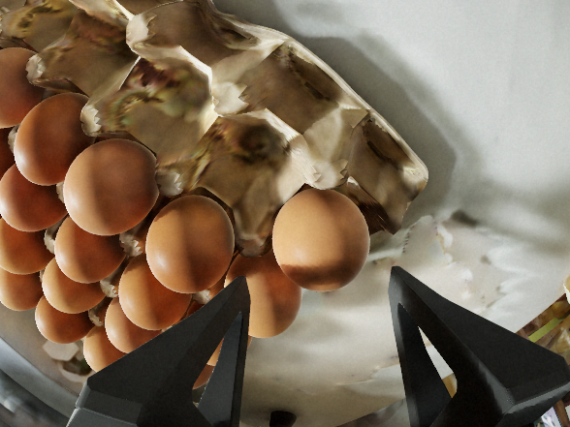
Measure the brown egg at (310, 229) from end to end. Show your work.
True size ≈ 4.3 cm
Edges: (285, 204), (356, 275)
Apparent size = √((356 - 285)² + (275 - 204)²) = 100 px
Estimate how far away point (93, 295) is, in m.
0.15
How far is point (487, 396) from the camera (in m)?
0.04
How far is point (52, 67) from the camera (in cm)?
8.8
